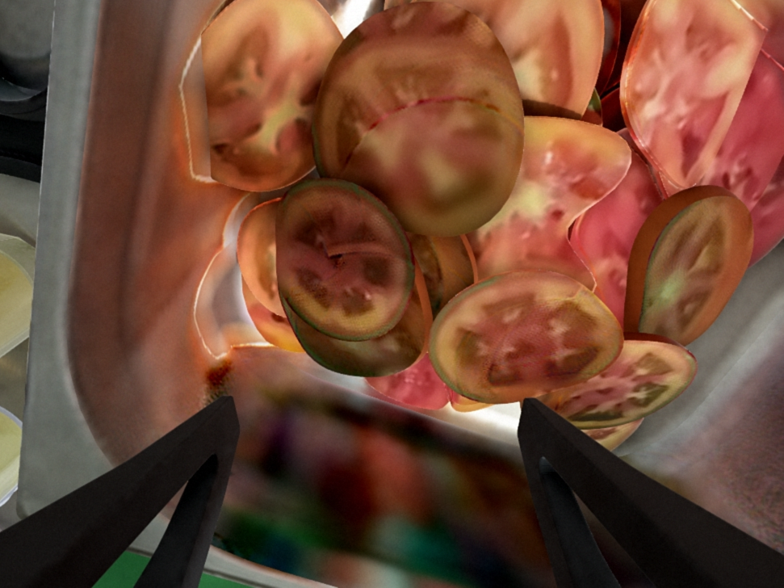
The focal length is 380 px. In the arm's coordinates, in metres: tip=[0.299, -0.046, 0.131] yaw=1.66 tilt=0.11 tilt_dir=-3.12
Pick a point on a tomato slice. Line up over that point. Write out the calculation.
Tomato slice: at (703, 231)
Where the gripper would land: (377, 324)
Offset right in the image ≈ 0.129 m
Offset up in the image ≈ 0.037 m
Image right, in the arm's axes = (cos(yaw), sin(yaw)) = (cos(1.66), sin(1.66)) = (-0.089, 0.996)
Image up, in the arm's axes = (-sin(yaw), cos(yaw)) = (-0.996, -0.089)
Move = offset right × image right + offset up × image up = 0.129 × (-0.089, 0.996) + 0.037 × (-0.996, -0.089) = (-0.048, 0.125) m
New position = tip + move = (0.299, -0.046) + (-0.048, 0.125) = (0.251, 0.079) m
Distance to move = √((-0.048)² + 0.125²) = 0.134 m
Lined up to begin with (within 0.02 m)? 0.134 ≥ 0.02, so no
